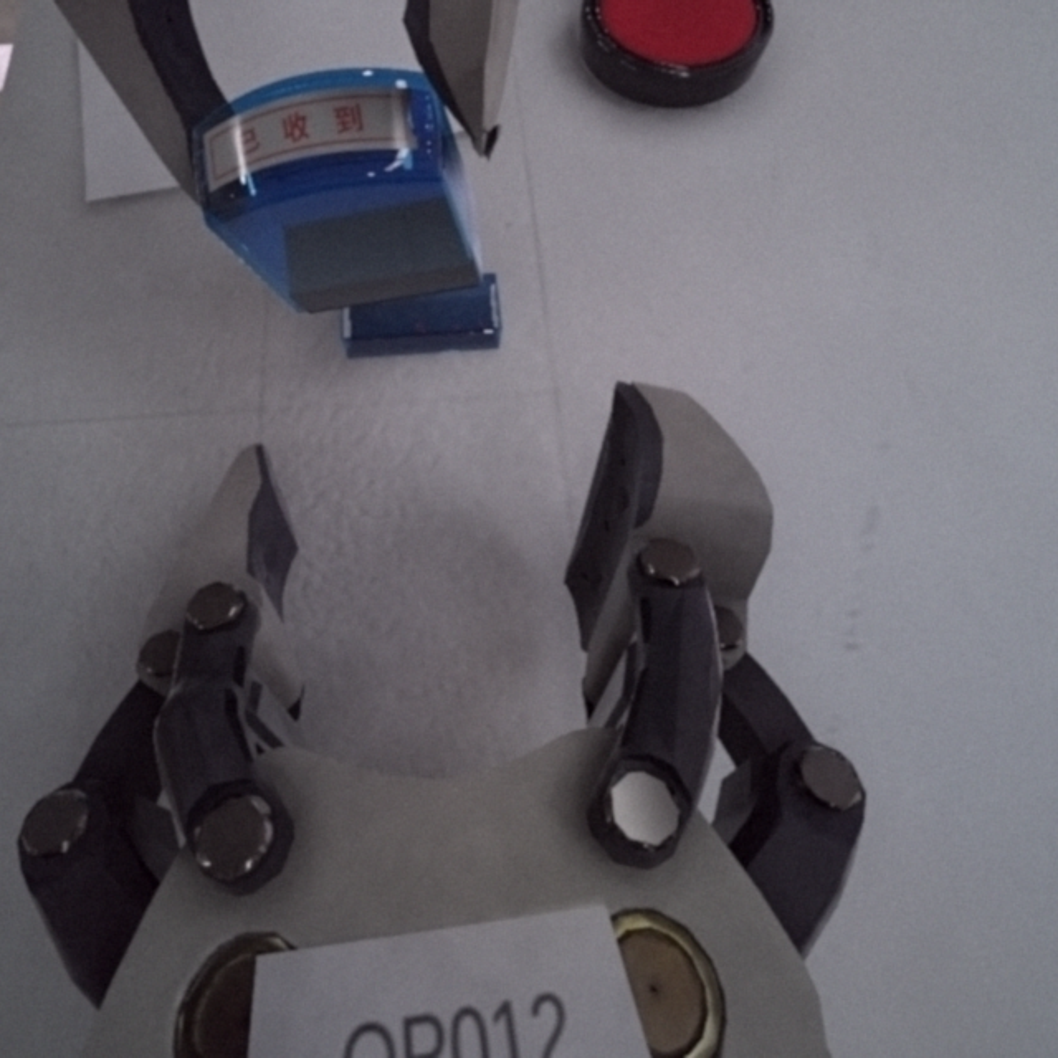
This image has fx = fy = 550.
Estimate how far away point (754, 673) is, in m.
0.085
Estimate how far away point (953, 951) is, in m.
0.127
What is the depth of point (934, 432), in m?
0.165
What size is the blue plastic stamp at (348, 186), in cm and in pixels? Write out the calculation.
Real size ≈ 4.9 cm
Edges: (202, 210), (464, 168)
Size in the image = √((464 - 202)² + (210 - 168)²) = 265 px
